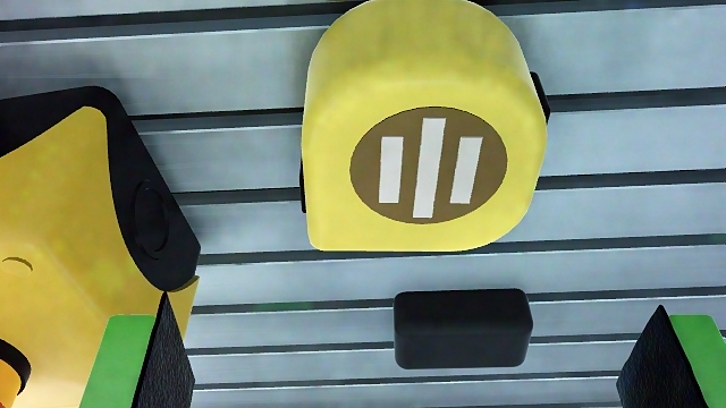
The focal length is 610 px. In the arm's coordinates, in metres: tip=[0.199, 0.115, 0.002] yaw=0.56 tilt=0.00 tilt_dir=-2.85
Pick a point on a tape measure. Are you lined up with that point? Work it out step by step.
Tape measure: pixel (406, 94)
Where the gripper would land: (397, 174)
Error right in the picture ≈ 0.002 m
Error up in the picture ≈ 0.021 m
Picture right, in the arm's axes = (cos(yaw), sin(yaw)) = (cos(0.56), sin(0.56)) = (0.847, 0.531)
Picture up, in the arm's axes = (-sin(yaw), cos(yaw)) = (-0.531, 0.847)
Move = error right × picture right + error up × picture up = 0.002 × (0.847, 0.531) + 0.021 × (-0.531, 0.847) = (-0.009, 0.019) m
Target = tip + move = (0.199, 0.115) + (-0.009, 0.019) = (0.190, 0.134) m
Length of the move = √((-0.009)² + 0.019²) = 0.021 m
Lined up (within 0.02 m)? 0.021 ≥ 0.02, so no
